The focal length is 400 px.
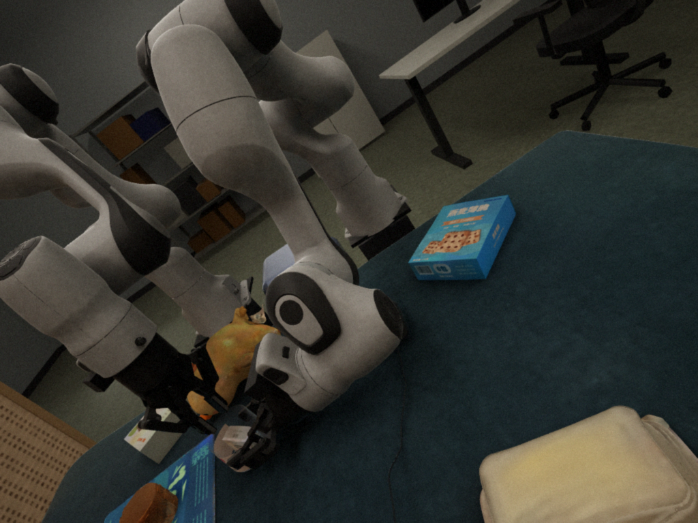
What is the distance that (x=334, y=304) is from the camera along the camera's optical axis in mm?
500

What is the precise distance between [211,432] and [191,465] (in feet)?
0.52

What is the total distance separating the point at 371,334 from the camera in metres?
0.49

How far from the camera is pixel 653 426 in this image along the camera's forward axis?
348 millimetres

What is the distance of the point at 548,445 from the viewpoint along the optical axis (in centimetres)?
34.0

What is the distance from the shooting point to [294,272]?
0.51 metres

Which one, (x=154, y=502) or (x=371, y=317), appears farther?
(x=154, y=502)

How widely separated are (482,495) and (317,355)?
0.782ft

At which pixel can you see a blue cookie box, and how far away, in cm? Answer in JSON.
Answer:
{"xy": [483, 225], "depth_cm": 66.8}

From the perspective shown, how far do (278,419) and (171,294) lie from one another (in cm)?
57.9

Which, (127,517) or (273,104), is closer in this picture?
(127,517)

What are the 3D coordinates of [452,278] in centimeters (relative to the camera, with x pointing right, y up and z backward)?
(17.5, -2.8, -67.9)

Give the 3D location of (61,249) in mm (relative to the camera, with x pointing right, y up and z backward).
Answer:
(-341, 14, -476)

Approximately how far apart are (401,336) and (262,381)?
190mm

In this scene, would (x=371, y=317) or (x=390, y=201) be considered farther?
(x=390, y=201)

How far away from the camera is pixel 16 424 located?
4.152 ft

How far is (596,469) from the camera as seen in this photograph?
303 mm

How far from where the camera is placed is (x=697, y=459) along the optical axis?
0.32 m
